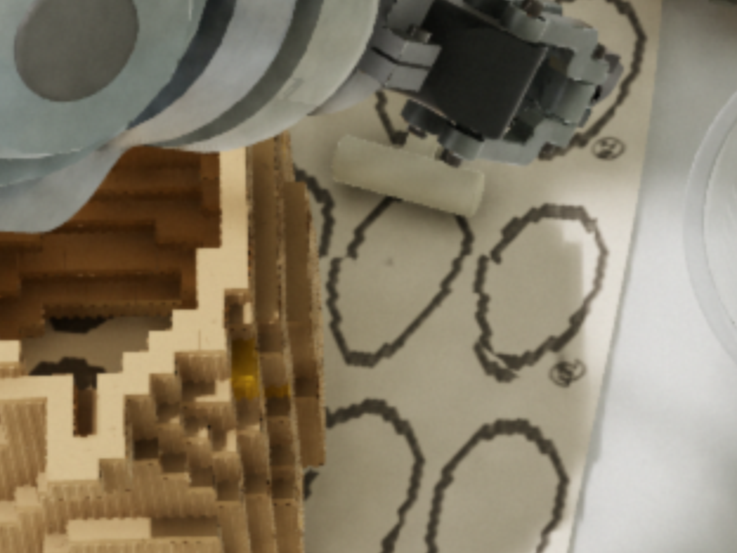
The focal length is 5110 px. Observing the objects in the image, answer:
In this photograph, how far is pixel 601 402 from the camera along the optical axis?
1.395m

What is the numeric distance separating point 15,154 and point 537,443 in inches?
16.59

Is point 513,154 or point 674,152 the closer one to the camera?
point 513,154

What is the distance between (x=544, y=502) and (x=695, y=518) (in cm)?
4.1

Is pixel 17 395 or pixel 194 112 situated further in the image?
pixel 17 395

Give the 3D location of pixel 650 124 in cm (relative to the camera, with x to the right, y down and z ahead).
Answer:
(8.0, -4.3, 144.8)

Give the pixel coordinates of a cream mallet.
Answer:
(400,178)

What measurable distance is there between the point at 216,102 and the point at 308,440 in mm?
289

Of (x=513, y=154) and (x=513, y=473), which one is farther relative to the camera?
(x=513, y=473)

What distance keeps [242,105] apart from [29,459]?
0.216 metres

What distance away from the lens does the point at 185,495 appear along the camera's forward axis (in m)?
1.282

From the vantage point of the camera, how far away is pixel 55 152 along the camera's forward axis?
987mm

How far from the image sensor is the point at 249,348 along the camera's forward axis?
1.278 metres

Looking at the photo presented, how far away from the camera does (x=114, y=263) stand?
55.37 inches

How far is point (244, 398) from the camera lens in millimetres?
1280

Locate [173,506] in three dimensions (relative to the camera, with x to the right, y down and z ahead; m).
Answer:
(-0.049, 0.058, 1.285)

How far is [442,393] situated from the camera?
4.579ft

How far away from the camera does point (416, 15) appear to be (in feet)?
3.761
